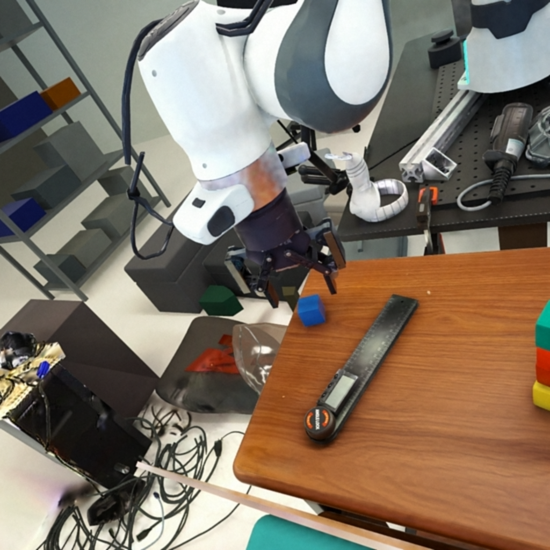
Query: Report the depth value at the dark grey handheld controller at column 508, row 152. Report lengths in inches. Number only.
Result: 24.3
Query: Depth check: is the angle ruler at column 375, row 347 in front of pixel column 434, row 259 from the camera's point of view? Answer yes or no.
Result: yes
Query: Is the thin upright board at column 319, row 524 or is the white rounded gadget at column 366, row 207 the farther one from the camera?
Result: white rounded gadget
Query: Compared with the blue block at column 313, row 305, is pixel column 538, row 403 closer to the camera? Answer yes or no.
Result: yes
